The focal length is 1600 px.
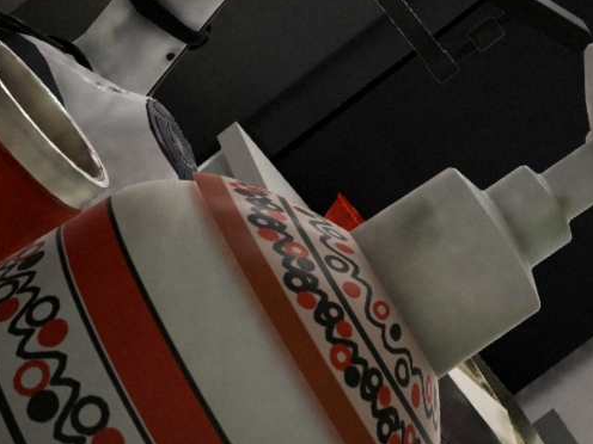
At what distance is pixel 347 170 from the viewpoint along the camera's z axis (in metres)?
2.57

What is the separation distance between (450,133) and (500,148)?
9.3 cm

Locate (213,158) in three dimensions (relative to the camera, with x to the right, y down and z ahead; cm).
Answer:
(-12.8, -9.9, 248.0)

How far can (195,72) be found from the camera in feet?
9.25

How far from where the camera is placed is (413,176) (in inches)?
102.40

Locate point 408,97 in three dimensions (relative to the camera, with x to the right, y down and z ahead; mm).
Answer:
(177, -198, 2543)

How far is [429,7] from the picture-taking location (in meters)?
2.49

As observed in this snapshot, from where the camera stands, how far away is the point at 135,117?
1.01 meters

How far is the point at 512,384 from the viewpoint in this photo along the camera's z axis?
9.199 feet

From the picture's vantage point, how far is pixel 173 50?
1.13 metres

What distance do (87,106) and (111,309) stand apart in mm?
782

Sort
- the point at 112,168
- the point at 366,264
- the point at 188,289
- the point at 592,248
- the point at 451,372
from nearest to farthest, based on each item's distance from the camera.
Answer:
the point at 188,289
the point at 366,264
the point at 112,168
the point at 451,372
the point at 592,248

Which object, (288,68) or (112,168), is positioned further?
(288,68)

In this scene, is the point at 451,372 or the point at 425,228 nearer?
the point at 425,228

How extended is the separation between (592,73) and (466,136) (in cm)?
232.9

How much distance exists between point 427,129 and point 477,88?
10.3 cm

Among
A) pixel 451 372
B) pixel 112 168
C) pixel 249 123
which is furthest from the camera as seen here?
pixel 249 123

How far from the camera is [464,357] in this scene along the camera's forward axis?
0.28 metres

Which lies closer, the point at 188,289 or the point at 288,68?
the point at 188,289

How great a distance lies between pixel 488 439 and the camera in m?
1.96

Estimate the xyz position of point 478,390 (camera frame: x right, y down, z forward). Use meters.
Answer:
(0.253, 0.235, 2.218)

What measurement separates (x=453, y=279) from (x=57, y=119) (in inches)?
13.49

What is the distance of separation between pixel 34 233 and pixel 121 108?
48.7 cm
